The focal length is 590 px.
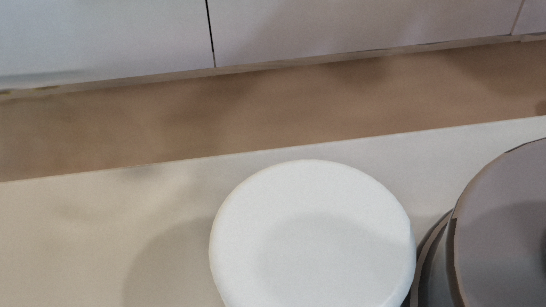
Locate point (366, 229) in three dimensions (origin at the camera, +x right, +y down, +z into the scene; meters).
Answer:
(0.025, 0.020, 0.154)

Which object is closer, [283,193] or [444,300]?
[444,300]

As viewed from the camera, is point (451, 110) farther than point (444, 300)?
Yes

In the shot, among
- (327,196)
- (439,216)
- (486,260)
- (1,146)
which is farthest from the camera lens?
(1,146)

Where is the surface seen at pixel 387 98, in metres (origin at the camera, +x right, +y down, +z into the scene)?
(0.279, -0.134, 1.428)

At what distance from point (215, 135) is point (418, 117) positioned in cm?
48.1

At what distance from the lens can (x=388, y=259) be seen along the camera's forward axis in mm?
149

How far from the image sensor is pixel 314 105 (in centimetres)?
141.9

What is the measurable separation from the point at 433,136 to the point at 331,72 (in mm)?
1278

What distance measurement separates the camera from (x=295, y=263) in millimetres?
148

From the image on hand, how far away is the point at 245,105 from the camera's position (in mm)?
1424

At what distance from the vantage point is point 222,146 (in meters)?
1.347

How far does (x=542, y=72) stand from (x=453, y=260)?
4.901ft

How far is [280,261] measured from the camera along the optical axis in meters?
0.149

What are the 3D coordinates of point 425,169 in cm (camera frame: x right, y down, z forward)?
(5.7, 0.6, 21.9)

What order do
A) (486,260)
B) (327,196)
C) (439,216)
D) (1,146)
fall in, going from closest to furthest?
(486,260) → (327,196) → (439,216) → (1,146)

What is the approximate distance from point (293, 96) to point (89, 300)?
49.96 inches

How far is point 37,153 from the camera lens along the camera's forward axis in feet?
4.416

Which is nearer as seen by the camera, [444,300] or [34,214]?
[444,300]

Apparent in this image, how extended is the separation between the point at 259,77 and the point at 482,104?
0.546 m

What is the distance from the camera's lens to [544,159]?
6.00 inches

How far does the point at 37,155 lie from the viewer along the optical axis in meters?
1.343

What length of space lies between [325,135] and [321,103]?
99 millimetres
